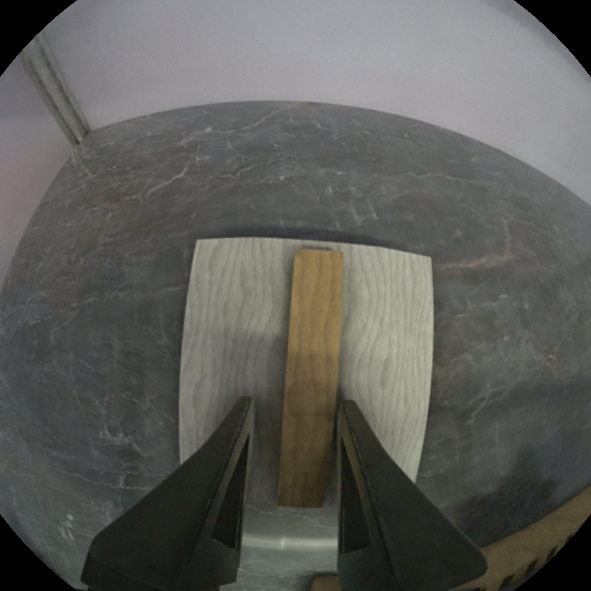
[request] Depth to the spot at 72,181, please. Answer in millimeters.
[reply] 183 mm
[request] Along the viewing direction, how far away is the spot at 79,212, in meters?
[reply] 0.17 m
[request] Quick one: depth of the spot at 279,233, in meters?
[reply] 0.15 m
